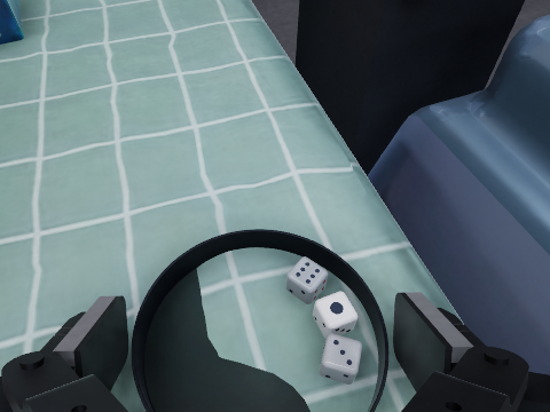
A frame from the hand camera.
The white die located at 299,283 sits 0.160 metres from the camera.
The distance from the camera to the surface at 358,330 is 0.159 metres.
The distance from the camera to the surface at 372,206 exceeds that to the surface at 523,382 by 0.106 metres.
Seen from the camera, the surface at 356,147 lies at a depth of 0.449 metres.
